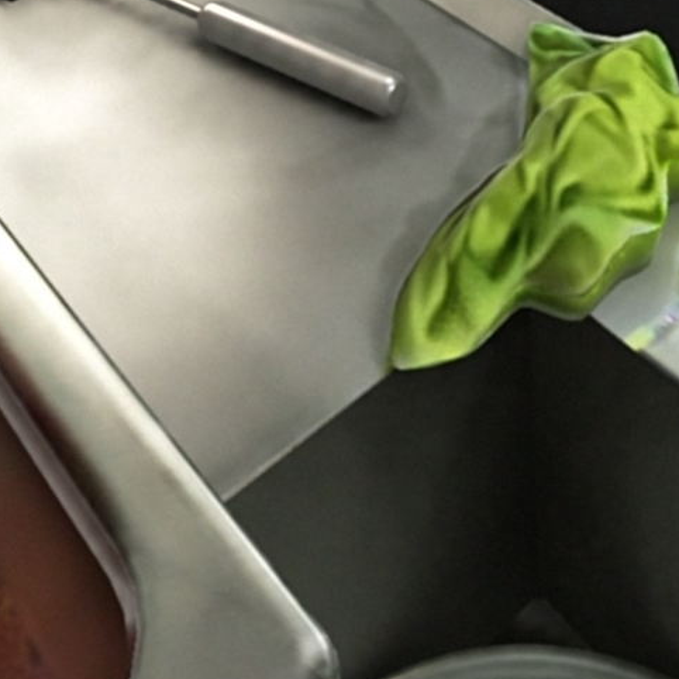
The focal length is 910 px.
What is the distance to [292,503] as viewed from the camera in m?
0.309

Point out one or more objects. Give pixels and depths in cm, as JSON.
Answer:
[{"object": "green cloth", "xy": [581, 171], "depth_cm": 29.4}]

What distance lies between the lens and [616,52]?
0.335 meters

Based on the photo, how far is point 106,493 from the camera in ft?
0.575

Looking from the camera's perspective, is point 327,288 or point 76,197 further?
point 76,197

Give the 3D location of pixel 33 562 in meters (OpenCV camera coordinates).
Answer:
(-0.068, 0.049, 0.232)

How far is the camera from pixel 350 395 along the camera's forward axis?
0.977 feet

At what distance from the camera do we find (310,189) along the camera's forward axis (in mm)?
354

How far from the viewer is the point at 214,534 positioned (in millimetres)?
166

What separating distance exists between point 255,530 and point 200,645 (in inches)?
5.88

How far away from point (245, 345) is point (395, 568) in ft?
0.403

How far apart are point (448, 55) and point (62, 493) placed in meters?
0.266

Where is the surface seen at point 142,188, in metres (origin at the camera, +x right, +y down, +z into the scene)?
(-0.076, -0.061, 0.370)

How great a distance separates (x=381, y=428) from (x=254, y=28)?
0.608ft

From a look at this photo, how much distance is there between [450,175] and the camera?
0.345m

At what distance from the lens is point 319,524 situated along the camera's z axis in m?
0.327
